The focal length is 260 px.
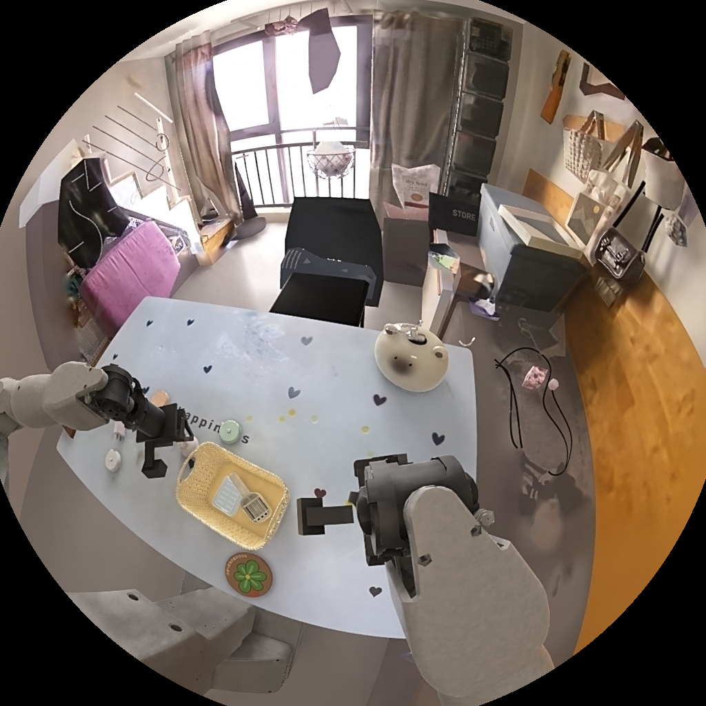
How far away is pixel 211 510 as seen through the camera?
0.392 meters

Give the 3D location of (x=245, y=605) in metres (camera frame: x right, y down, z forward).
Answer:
(-0.348, 0.816, 0.493)

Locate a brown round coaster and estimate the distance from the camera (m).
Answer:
(258, 575), 0.328 m

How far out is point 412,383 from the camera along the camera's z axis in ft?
1.750

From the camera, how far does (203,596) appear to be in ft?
1.445

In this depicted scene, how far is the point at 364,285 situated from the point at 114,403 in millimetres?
1131

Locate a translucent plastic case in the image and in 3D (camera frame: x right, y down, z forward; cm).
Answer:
(229, 496), at (-24.1, 28.0, 40.9)

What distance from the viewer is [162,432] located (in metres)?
0.361

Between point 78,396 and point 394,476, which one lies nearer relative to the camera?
point 394,476

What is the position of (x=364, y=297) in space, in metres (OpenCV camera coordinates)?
(0.054, -0.262, 1.198)

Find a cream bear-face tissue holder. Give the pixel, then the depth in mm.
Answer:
(404, 346), 514 mm

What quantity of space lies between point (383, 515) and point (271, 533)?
1.071ft

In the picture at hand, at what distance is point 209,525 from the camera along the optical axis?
12.40 inches

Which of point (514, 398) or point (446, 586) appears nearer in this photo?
point (446, 586)

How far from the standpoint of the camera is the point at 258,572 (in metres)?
0.331

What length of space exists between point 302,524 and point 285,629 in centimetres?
88.1

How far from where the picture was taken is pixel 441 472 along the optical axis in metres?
0.138

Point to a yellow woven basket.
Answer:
(253, 483)

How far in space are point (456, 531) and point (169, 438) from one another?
0.479m

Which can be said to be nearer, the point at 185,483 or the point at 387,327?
the point at 185,483

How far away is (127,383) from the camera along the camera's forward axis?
0.286 m
